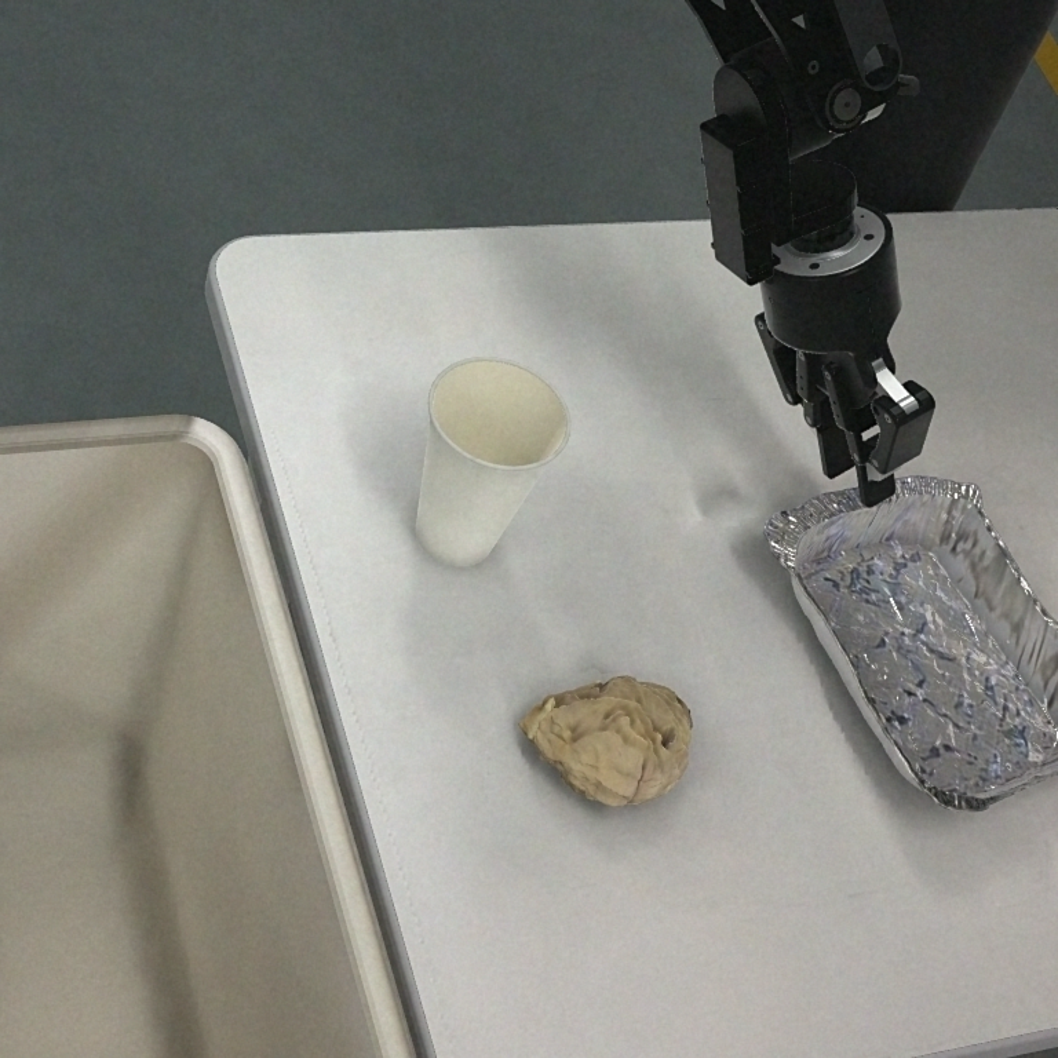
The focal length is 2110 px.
Tell me the width of the white paper cup in the real world. (Unit: centimetres) Reply in plain English. It's about 6.7cm across.
Check whether the width of the crumpled beige paper located at x=597, y=721 is under 18cm. Yep.
How far does the white paper cup extend at its longest in centimetres? Reply in plain English. 11.8cm.
i need the depth for the white paper cup
(Unit: centimetres) Reply in plain English. The depth is 110.9cm.
